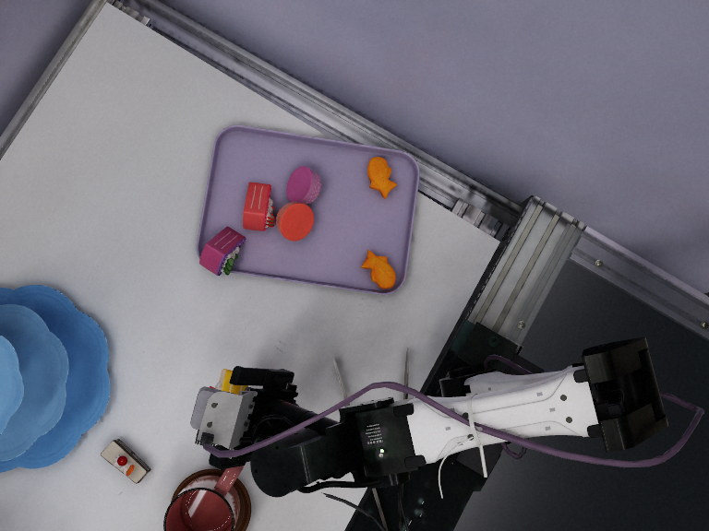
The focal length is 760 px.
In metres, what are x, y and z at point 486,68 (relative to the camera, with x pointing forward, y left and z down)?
(0.888, -0.154, -0.231)

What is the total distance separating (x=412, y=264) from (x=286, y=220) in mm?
202

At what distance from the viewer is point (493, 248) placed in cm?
115.9

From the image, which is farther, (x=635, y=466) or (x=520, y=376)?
(x=520, y=376)

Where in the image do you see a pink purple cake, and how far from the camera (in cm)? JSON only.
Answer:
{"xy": [308, 184], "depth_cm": 109.7}

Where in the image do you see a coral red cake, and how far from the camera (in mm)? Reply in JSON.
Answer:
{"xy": [259, 220], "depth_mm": 1097}

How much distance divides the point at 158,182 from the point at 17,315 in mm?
283

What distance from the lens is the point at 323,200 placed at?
1.146 meters

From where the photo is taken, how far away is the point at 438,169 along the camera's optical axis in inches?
48.10

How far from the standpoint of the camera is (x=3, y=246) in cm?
110.3

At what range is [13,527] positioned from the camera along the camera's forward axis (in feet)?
3.459

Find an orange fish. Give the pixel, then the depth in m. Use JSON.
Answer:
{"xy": [378, 263], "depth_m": 1.127}

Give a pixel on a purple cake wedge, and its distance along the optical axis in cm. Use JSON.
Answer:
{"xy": [215, 263], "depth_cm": 107.6}

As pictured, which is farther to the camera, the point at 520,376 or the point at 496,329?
the point at 496,329

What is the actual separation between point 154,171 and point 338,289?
12.87 inches

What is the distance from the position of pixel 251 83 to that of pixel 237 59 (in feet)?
0.142

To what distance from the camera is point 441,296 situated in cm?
114.3

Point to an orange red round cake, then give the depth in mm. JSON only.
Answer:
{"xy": [301, 218], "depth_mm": 1107}

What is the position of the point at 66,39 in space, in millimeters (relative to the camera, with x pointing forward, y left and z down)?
(1163, 441, -347)

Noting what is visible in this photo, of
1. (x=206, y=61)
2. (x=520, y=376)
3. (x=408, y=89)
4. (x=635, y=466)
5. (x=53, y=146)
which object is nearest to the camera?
(x=635, y=466)

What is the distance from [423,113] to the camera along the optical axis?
1107mm

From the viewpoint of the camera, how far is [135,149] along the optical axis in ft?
3.730
